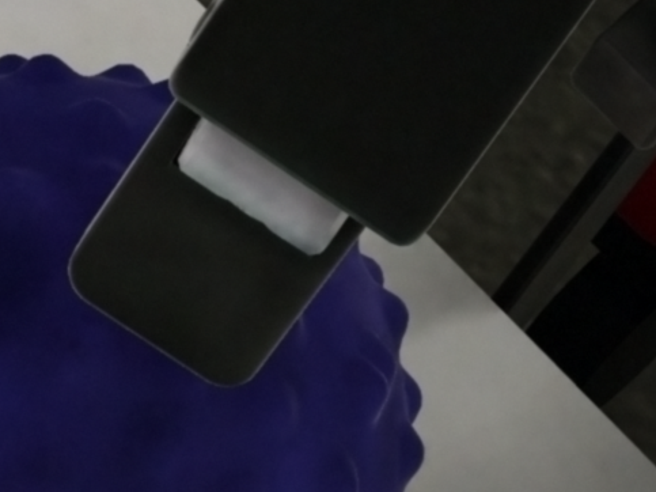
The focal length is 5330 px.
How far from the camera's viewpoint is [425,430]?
83.2 centimetres

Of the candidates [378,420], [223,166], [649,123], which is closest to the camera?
[223,166]

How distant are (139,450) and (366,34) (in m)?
0.100

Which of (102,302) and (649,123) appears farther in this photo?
(649,123)

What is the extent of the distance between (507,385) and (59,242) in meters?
0.293

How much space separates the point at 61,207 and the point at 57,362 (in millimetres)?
19

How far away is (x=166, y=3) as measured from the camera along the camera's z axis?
2.866 feet

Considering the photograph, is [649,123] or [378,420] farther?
[649,123]

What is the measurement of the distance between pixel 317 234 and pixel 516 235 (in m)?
1.460

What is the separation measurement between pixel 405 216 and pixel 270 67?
0.018 m

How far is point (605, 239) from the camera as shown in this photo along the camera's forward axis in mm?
1833

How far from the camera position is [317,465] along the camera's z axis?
570 mm

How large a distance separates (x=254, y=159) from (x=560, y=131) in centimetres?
152.1

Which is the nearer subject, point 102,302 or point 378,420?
point 102,302

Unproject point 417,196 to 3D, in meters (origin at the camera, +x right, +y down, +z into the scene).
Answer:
(0.008, -0.004, 0.475)

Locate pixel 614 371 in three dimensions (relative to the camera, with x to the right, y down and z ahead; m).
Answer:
(0.101, 0.044, 1.878)

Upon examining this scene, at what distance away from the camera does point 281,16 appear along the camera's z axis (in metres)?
0.470

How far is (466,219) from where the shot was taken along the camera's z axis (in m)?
1.948

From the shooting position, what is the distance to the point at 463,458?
0.832m

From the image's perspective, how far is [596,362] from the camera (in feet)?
6.060

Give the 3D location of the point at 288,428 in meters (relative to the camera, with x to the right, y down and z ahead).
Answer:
(-0.004, 0.019, 0.566)

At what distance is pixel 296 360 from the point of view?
570 millimetres

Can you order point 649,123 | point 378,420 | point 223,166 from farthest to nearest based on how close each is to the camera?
1. point 649,123
2. point 378,420
3. point 223,166
